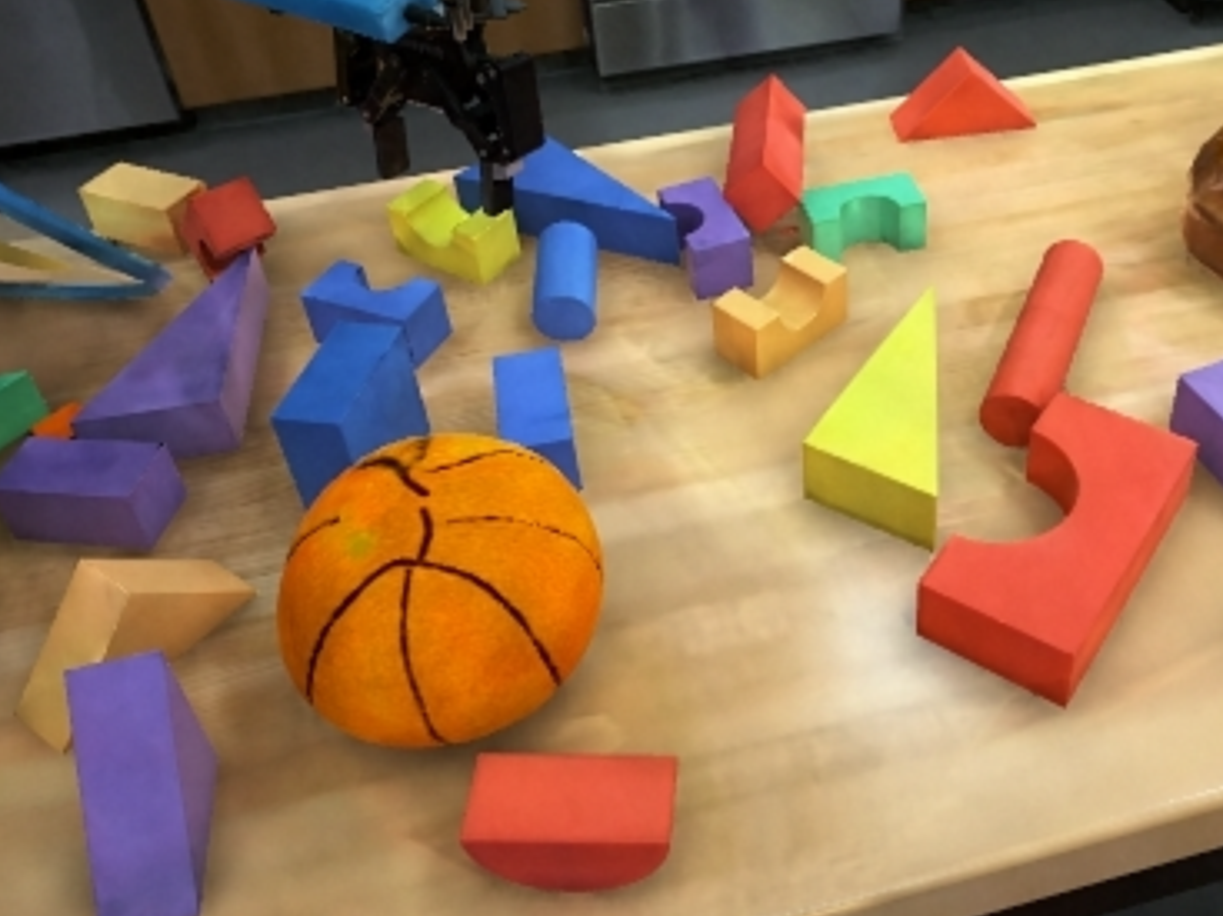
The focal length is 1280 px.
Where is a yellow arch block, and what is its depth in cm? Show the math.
Position in the image: (424, 204)
Opposite edges: (386, 204), (519, 257)
Apparent size = sqrt((519 - 386)^2 + (257 - 204)^2) = 143 px
True size ≈ 9.0 cm
Depth = focal length * true size / apparent size = 1280 * 9.0 / 143 = 80.6 cm
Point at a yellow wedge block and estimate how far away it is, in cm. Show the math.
Position in the image: (894, 438)
Opposite edges: (823, 418), (935, 418)
Apparent size = 935 - 823 = 112 px
True size ≈ 5.7 cm
Depth = focal length * true size / apparent size = 1280 * 5.7 / 112 = 65.1 cm
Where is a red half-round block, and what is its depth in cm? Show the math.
Position in the image: (584, 821)
Opposite edges: (463, 822), (673, 822)
Apparent size = 673 - 463 = 210 px
True size ≈ 7.9 cm
Depth = focal length * true size / apparent size = 1280 * 7.9 / 210 = 48.2 cm
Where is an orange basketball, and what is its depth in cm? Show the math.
Position in the image: (431, 651)
Opposite edges: (280, 589), (602, 589)
Apparent size = 602 - 280 = 322 px
True size ≈ 12.9 cm
Depth = focal length * true size / apparent size = 1280 * 12.9 / 322 = 51.3 cm
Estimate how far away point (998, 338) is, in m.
0.76
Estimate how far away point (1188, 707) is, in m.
0.56
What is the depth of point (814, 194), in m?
0.82
